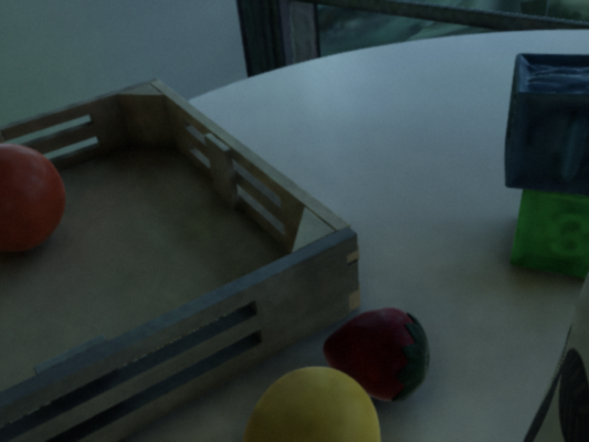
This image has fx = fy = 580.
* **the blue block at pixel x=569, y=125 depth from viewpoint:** 0.284 meters
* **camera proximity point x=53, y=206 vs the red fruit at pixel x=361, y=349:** the red fruit at pixel x=361, y=349
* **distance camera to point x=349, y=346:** 0.260 meters
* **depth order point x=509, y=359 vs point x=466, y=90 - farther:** point x=466, y=90
